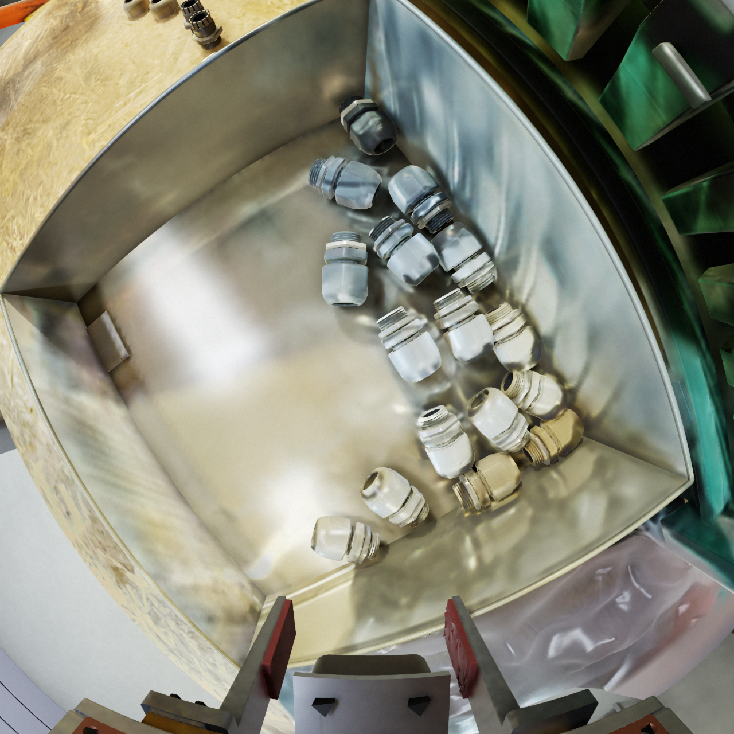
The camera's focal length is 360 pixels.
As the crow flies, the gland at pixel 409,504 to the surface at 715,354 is 21.1 cm.
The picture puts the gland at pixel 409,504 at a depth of 22.5 cm.
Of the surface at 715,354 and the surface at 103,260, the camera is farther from the surface at 103,260.
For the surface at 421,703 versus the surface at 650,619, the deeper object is the surface at 650,619.
